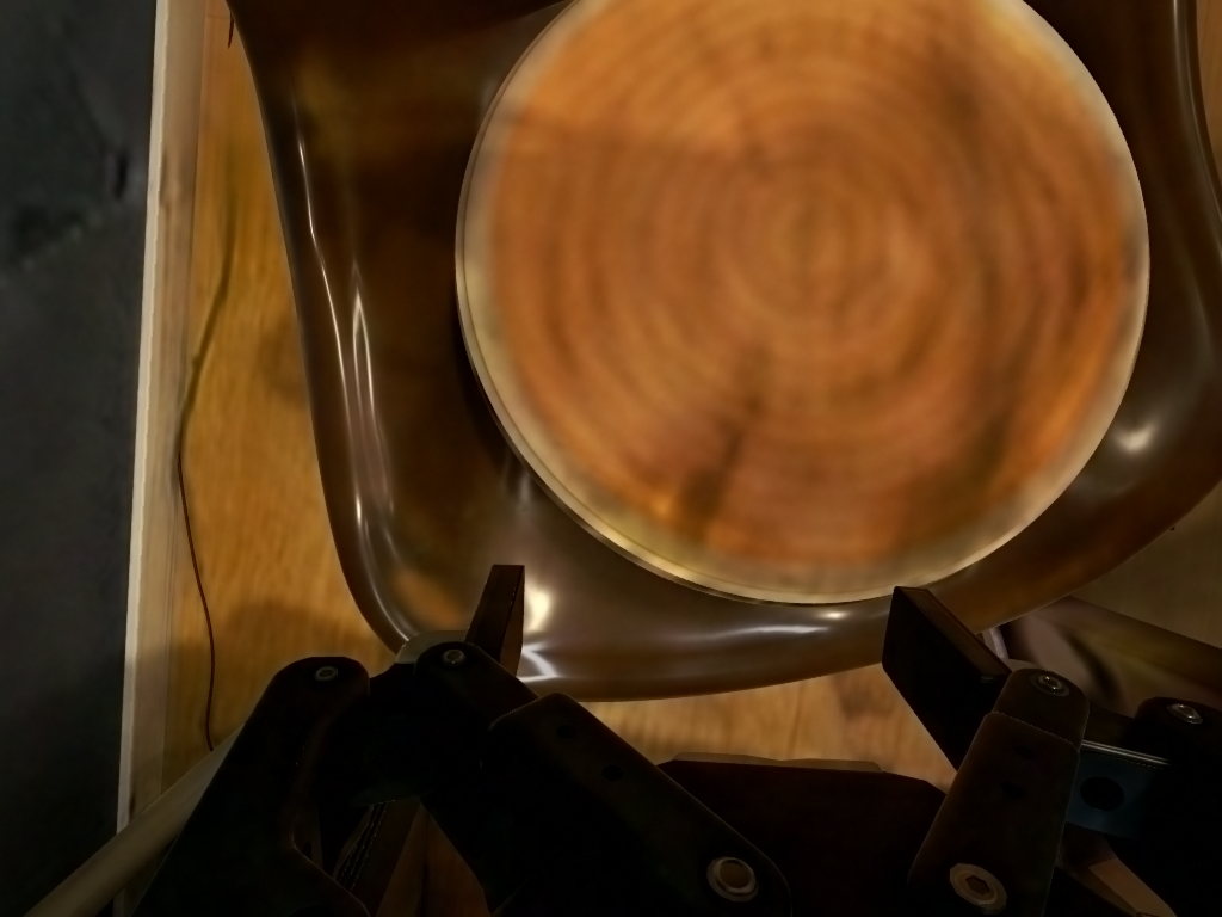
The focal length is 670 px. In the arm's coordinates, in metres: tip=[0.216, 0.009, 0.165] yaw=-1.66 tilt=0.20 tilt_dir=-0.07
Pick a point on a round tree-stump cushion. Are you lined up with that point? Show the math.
Round tree-stump cushion: pixel (660, 334)
Going straight down, the gripper lands at: (651, 511)
Offset right in the picture ≈ 0.000 m
Offset up in the picture ≈ 0.083 m
Picture right, in the arm's axes = (cos(yaw), sin(yaw)) = (cos(-1.66), sin(-1.66)) = (-0.089, -0.996)
Picture up, in the arm's axes = (-sin(yaw), cos(yaw)) = (0.996, -0.089)
Move = offset right × picture right + offset up × picture up = 0.000 × (-0.089, -0.996) + 0.083 × (0.996, -0.089) = (0.083, -0.007) m
Goal = tip + move = (0.216, 0.009) + (0.083, -0.007) = (0.299, 0.002) m
Length of the move = √(0.083² + (-0.007)²) = 0.083 m
Lined up (within 0.02 m)? 0.083 ≥ 0.02, so no
